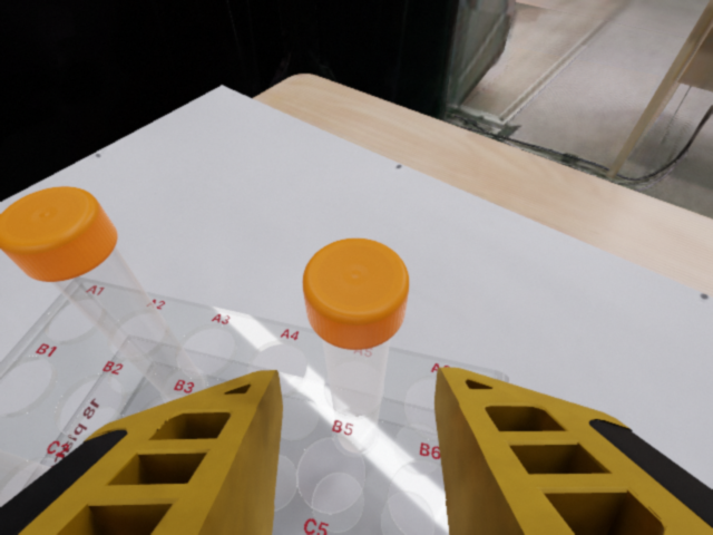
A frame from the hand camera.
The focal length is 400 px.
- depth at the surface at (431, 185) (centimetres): 28.1
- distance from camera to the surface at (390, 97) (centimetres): 156.6
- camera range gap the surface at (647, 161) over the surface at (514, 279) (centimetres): 119.6
